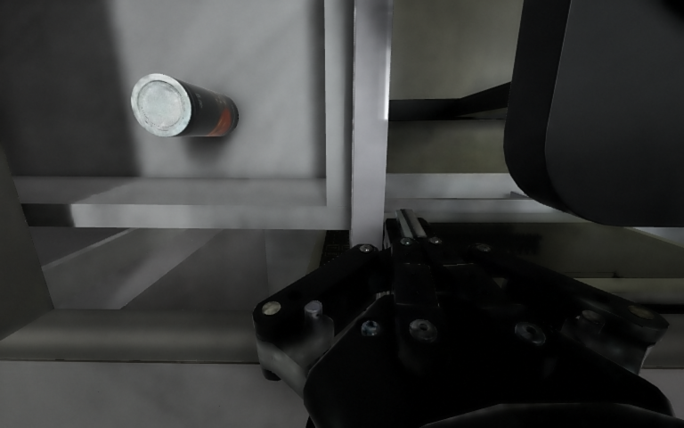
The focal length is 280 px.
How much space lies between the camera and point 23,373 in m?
0.130

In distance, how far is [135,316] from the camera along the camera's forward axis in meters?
0.158

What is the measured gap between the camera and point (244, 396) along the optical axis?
0.131 m

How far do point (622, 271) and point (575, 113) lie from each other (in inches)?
14.61

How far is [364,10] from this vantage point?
4.95 inches

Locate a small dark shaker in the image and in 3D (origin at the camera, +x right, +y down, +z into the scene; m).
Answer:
(223,111), at (-0.103, -0.089, 0.241)

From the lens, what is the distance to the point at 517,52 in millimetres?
71

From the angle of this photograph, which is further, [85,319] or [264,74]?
[264,74]

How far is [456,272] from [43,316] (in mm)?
221

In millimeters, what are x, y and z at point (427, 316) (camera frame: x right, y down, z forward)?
(23, 27, 74)

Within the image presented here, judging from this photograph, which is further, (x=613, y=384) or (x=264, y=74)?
(x=264, y=74)

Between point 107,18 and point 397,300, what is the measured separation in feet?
1.168

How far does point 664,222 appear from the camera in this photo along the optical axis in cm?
6.6

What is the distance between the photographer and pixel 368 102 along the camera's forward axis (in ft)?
0.447

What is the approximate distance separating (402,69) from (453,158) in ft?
1.140

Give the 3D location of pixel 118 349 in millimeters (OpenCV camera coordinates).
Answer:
(-107, 65, 134)

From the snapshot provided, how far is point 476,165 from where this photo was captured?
3.278ft

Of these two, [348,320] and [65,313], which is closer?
[348,320]
